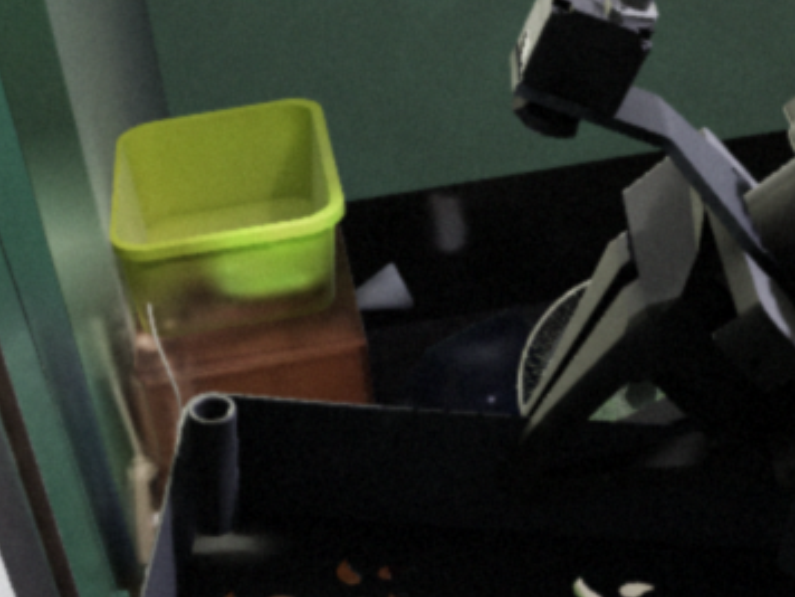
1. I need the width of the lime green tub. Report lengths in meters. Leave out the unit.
0.36
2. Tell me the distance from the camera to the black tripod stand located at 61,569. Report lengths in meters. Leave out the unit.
1.31
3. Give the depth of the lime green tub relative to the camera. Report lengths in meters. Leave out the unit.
2.02
